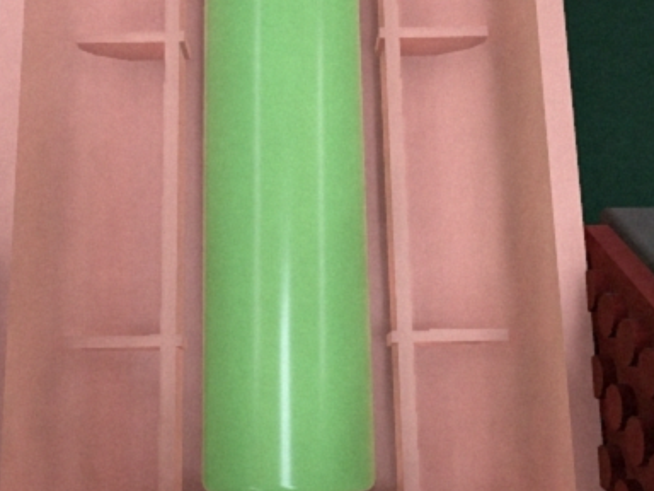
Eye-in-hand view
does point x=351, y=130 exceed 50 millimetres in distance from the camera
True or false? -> True.
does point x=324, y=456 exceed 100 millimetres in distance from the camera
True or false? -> False.
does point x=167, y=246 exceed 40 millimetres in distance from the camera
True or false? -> True.
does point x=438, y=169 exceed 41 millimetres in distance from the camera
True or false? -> True.
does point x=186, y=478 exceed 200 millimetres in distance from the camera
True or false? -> False.
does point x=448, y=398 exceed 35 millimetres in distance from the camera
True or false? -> True.
